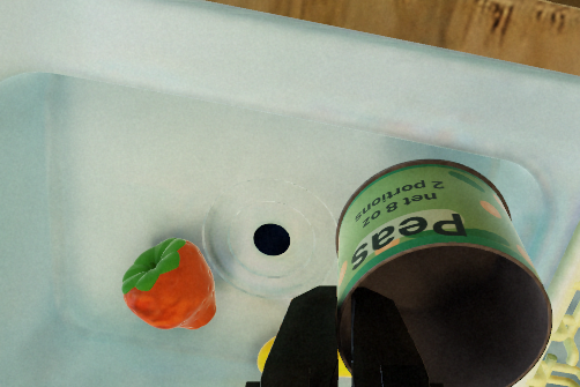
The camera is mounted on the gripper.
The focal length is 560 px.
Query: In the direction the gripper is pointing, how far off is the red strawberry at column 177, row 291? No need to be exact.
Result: 6 cm.
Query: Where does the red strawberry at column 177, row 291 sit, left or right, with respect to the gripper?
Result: Left.
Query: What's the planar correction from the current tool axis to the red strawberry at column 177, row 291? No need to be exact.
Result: Left by 7 cm / down by 3 cm.
